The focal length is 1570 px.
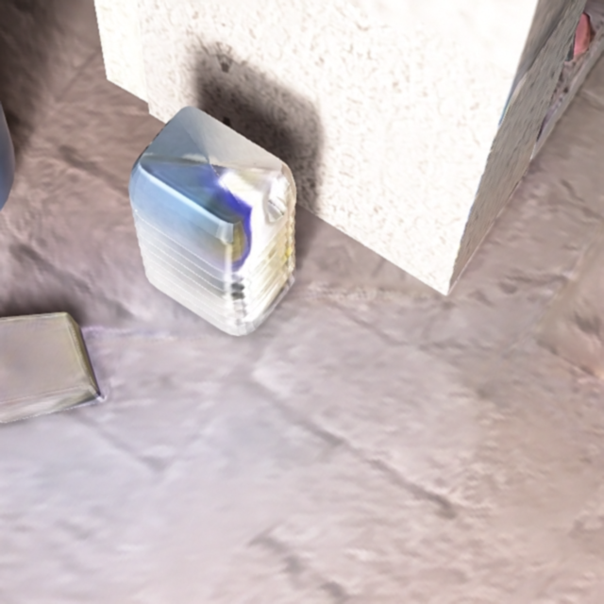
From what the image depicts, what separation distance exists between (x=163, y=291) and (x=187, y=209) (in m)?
0.22

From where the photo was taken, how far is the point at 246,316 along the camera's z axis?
157.6 cm

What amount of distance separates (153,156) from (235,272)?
135 mm

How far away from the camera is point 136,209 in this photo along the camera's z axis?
146.8 centimetres

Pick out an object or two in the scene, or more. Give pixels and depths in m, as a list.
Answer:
- plastic jug [252, 294]: 1.541 m

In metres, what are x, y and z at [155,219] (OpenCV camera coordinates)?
(-0.136, -0.077, 1.457)

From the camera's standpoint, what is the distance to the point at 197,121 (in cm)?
143.6

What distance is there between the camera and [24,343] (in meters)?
1.55

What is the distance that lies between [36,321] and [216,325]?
0.18 m

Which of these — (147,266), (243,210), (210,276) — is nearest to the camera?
(243,210)

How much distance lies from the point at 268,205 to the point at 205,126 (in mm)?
93

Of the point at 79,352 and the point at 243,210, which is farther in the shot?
the point at 79,352

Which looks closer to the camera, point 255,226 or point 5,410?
point 255,226

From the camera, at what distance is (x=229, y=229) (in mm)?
1407

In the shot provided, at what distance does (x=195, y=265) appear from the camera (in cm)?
149.9

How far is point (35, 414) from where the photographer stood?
156.5 centimetres

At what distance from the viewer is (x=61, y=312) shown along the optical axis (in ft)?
5.15

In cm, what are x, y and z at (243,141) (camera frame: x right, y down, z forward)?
(-5.4, -14.7, 143.1)
